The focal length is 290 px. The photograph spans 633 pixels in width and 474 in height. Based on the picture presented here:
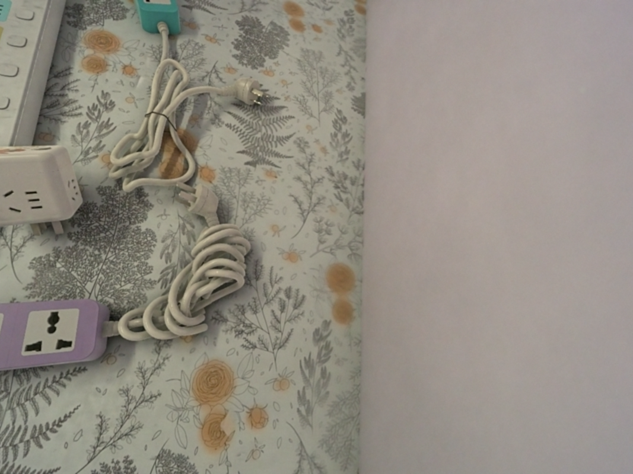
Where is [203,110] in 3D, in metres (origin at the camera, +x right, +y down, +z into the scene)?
(-0.152, -0.169, 0.383)

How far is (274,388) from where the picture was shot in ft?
0.970

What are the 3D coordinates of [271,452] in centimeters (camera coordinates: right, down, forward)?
(-4.3, 20.4, 27.5)

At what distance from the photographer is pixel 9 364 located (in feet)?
0.681

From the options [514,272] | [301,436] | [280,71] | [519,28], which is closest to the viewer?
[514,272]

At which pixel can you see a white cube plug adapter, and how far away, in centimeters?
[28,181], 22.4 centimeters

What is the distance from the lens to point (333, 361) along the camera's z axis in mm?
327

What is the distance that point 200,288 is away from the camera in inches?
10.69

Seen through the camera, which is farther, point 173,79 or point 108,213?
point 173,79

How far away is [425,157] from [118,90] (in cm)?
37.2

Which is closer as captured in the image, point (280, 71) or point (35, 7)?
point (35, 7)

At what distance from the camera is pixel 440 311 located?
0.792ft

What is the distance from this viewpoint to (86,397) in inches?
9.45

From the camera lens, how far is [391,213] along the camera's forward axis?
0.344 metres

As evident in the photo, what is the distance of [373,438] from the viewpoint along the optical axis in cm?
28.6

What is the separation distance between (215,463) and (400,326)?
0.681 feet

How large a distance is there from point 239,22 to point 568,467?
1.994 feet

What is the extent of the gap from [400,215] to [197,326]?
23.7cm
